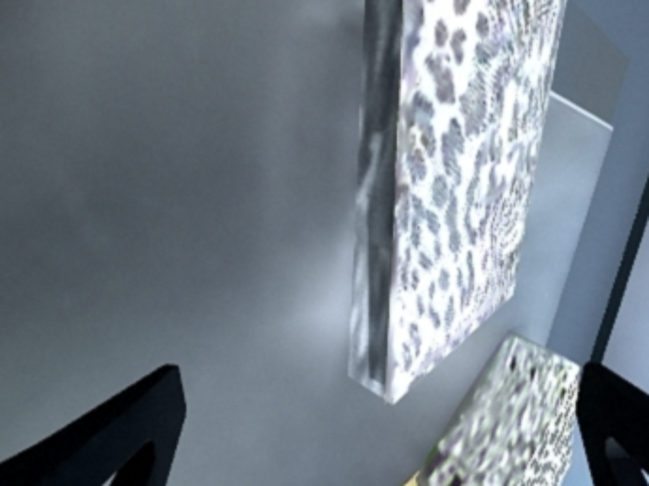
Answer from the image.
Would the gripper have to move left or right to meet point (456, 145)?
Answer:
right
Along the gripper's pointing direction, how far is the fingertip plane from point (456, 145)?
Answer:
about 114mm
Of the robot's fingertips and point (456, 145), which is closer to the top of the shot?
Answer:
point (456, 145)
